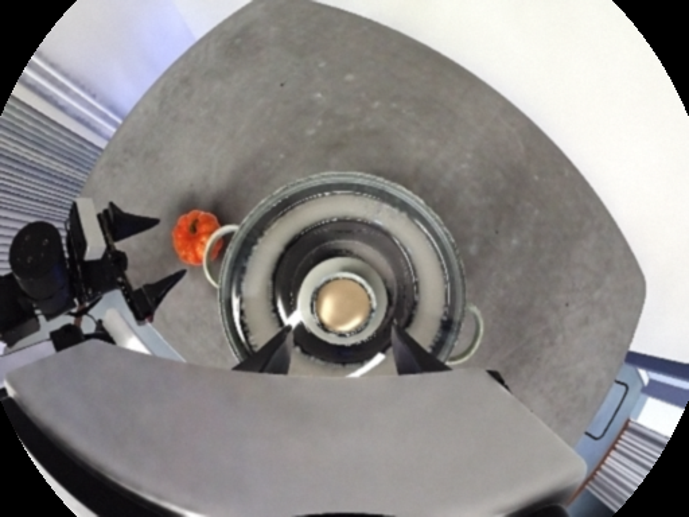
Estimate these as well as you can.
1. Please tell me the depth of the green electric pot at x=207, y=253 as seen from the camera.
about 243 mm
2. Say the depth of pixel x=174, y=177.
about 374 mm
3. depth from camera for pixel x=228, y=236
about 367 mm
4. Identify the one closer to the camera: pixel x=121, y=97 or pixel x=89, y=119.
pixel x=89, y=119
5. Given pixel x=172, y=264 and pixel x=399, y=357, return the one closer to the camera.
pixel x=399, y=357
